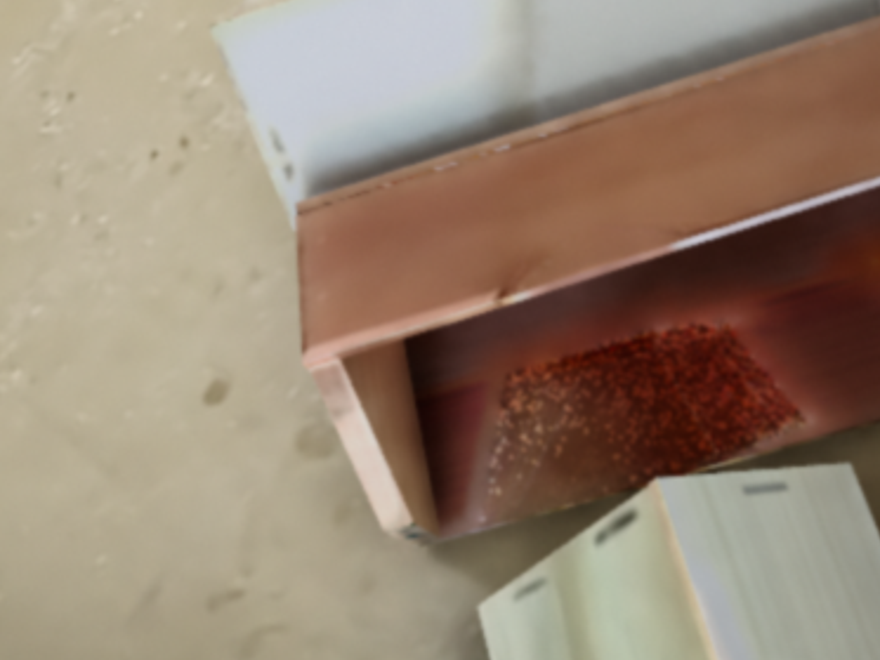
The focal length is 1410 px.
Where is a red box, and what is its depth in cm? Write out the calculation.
Position in the image: (609, 345)
Opposite edges: (613, 101), (713, 468)
Span in pixels = sqrt((713 - 613)^2 + (468 - 101)^2) = 380 px
Physical span ≈ 7.2 cm
Depth = focal length * physical span / span in pixels = 1410 * 7.2 / 380 = 26.7 cm
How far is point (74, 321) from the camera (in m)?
0.319
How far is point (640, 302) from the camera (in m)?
0.281
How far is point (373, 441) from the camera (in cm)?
25.1
